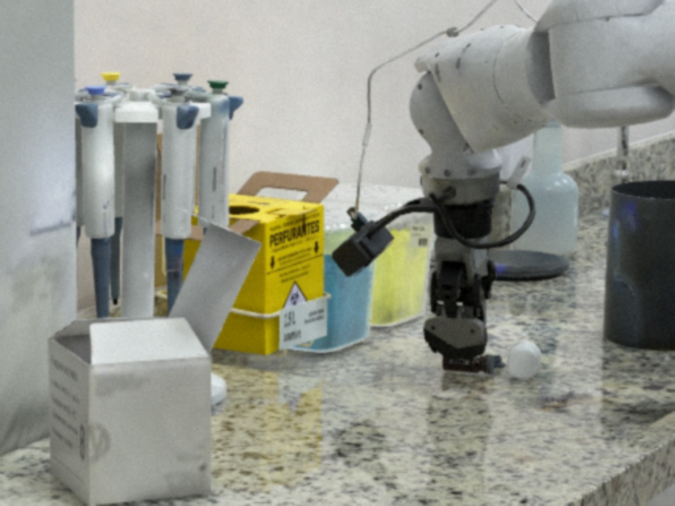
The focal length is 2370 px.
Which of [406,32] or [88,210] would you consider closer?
[88,210]

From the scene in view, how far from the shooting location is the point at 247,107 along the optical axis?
2504mm

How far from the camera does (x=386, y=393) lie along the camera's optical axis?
2.173 metres

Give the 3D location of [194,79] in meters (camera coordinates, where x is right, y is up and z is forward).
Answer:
(-0.145, 0.176, 2.406)

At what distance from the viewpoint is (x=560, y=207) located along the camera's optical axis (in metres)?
2.976

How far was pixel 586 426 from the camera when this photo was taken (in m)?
2.068

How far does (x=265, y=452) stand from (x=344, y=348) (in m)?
0.498

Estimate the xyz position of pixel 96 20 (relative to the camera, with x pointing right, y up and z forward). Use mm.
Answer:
(-228, 220, 2243)

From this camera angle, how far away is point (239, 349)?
231.3 centimetres

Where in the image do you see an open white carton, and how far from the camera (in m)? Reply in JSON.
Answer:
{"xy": [149, 451], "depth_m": 1.820}

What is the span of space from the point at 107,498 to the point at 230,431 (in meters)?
0.239

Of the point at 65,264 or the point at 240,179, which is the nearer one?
the point at 65,264

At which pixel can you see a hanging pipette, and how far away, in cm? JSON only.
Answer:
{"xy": [174, 154], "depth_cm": 204.4}

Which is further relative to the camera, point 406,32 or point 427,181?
point 406,32

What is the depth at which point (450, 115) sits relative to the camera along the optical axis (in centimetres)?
222.3

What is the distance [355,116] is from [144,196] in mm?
651

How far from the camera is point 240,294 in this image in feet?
7.550

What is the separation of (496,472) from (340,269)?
44.6 cm

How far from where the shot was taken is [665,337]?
96.82 inches

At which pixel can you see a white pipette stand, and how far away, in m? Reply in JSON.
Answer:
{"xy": [143, 162], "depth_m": 2.099}
